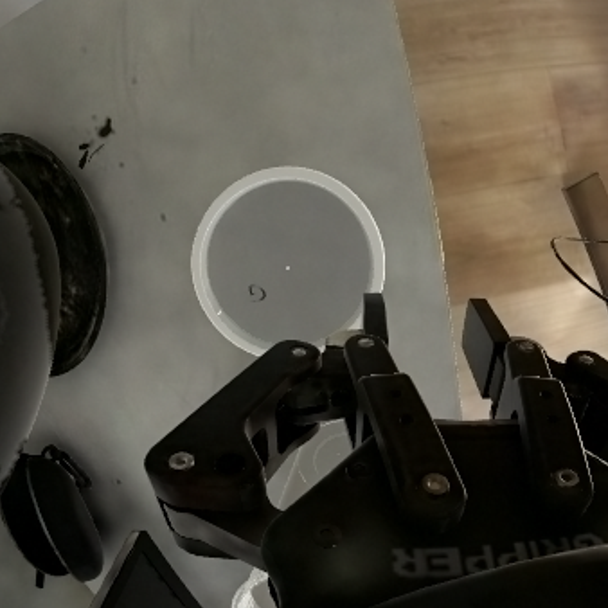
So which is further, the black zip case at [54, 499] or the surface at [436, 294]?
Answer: the black zip case at [54, 499]
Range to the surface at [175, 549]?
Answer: approx. 36.8 cm
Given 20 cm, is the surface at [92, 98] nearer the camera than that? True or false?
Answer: false
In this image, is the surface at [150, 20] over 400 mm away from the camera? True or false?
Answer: false
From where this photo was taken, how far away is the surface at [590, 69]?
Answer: approx. 67.5 cm
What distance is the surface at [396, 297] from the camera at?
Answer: approx. 26.1 cm
